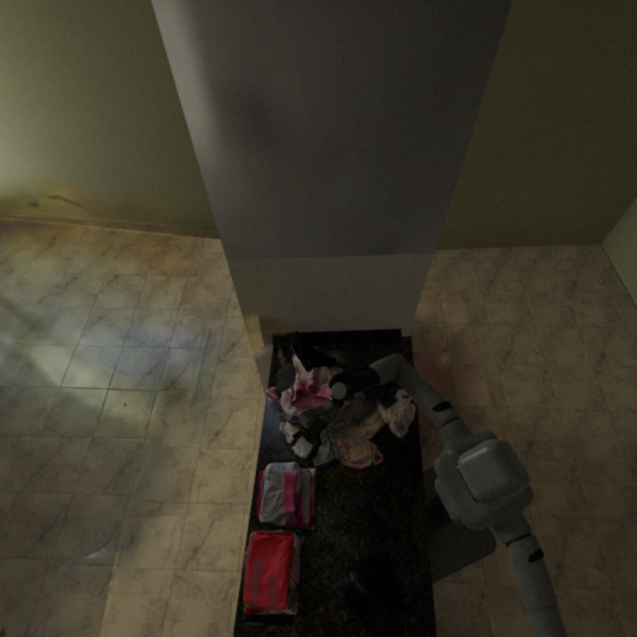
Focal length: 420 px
The multicoloured shirt @ (x=359, y=452) further away than the dark garment @ (x=382, y=597)? Yes or no?
yes
Looking at this photo, is point (x=473, y=537) farther from the camera than point (x=385, y=585)? Yes or no?
yes
Which sits further from the lens, point (x=303, y=474) or point (x=446, y=474)?
point (x=303, y=474)
From the viewpoint of this shot, is point (x=358, y=360) under 3 feet away? Yes or no?
no
Work out how far point (x=389, y=620) is from the camera's viewpoint.
around 4.7 feet
